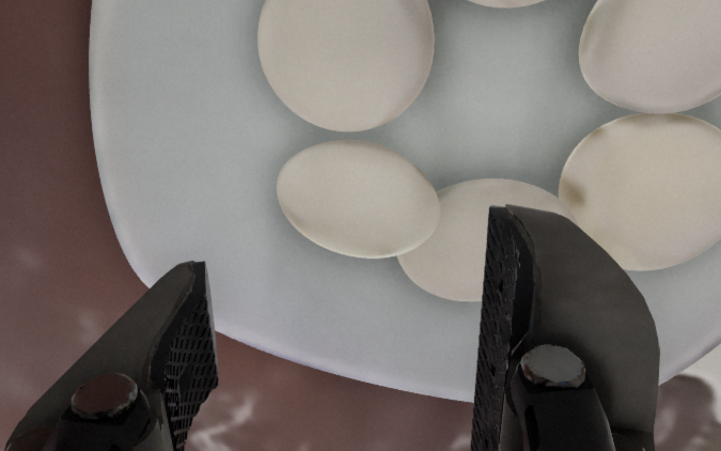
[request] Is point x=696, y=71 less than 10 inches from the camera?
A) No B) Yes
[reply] B
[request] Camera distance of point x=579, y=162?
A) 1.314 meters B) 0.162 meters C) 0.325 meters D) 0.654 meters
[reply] B
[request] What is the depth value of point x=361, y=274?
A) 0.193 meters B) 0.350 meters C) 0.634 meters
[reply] A
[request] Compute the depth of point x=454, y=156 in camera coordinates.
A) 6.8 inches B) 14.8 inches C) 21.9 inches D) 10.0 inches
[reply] A
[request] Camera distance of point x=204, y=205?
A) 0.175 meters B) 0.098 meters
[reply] A
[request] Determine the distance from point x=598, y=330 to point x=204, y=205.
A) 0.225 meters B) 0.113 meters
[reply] B
